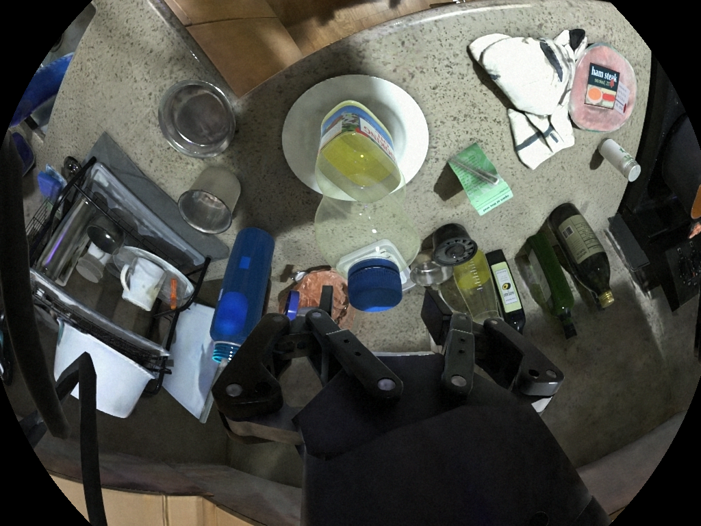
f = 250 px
(1) If I'm looking through this camera, how far away is the silver container located at x=209, y=206? Round it.
Solution: roughly 44cm
(2) If I'm looking through this camera, how far away is the white cloth towel located at x=542, y=65? Round it.
Solution: roughly 19cm
(3) If I'm looking through this camera, how far away is the dish rack located at x=103, y=324? Round it.
Solution: roughly 38cm
(4) If I'm looking through this camera, how far away is the pink meat package located at x=591, y=107? Round it.
Solution: roughly 23cm
(5) If I'm looking through this camera, how far away is point x=399, y=161? Round it.
Solution: roughly 38cm
(6) If I'm looking through this camera, how far away is the green carton located at x=477, y=166? Round it.
Solution: roughly 33cm
(7) What's the camera depth reading for point x=613, y=329? Round it.
Solution: roughly 37cm
